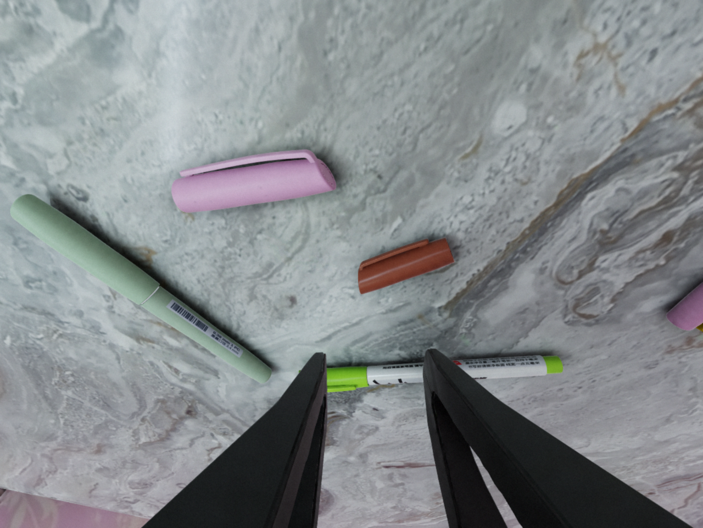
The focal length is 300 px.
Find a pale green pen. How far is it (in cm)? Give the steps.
Pixel: (185, 317)
Edges: (150, 295), (270, 376)
Size in the image = sqrt((270 - 150)^2 + (376 - 295)^2) = 145 px
Physical size: about 7.8 cm
Depth = focal length * physical size / size in the image = 300 * 7.8 / 145 = 16.1 cm
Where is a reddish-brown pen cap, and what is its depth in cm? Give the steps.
Pixel: (417, 262)
Edges: (358, 279), (449, 247)
Size in the image = sqrt((449 - 358)^2 + (279 - 247)^2) = 96 px
Physical size: about 3.9 cm
Depth = focal length * physical size / size in the image = 300 * 3.9 / 96 = 12.2 cm
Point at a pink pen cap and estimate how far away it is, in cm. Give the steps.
Pixel: (212, 190)
Edges: (171, 191), (328, 168)
Size in the image = sqrt((328 - 171)^2 + (191 - 168)^2) = 159 px
Physical size: about 5.8 cm
Depth = focal length * physical size / size in the image = 300 * 5.8 / 159 = 10.9 cm
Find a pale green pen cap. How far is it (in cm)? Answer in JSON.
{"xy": [73, 237], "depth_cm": 12.7}
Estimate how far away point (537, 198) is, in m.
0.114
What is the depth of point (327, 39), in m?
0.091
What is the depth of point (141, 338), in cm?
18.1
